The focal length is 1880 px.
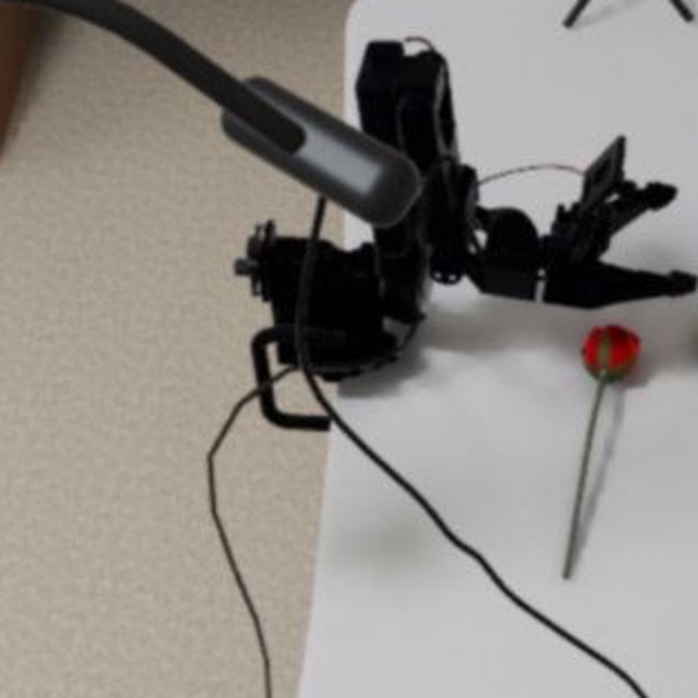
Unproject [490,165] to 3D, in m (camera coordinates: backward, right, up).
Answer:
(-1.527, 0.113, 0.148)

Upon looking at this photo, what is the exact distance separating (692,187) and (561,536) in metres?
0.35

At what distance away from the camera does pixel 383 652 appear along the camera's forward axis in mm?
1235

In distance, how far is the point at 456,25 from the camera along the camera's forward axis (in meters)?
1.65

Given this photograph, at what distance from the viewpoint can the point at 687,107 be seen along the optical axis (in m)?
1.54

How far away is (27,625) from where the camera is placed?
2224 mm

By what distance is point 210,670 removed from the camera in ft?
7.08

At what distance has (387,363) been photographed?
1400 mm

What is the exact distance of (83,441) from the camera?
240.4 centimetres

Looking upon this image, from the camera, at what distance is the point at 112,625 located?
7.256 ft

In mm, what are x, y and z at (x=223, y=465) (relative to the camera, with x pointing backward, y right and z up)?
(-2353, -157, -146)

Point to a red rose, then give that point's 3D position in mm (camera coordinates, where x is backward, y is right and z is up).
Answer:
[619, 359], at (-1339, 190, -7)

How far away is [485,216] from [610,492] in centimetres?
20.8

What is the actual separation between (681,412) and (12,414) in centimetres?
129.7
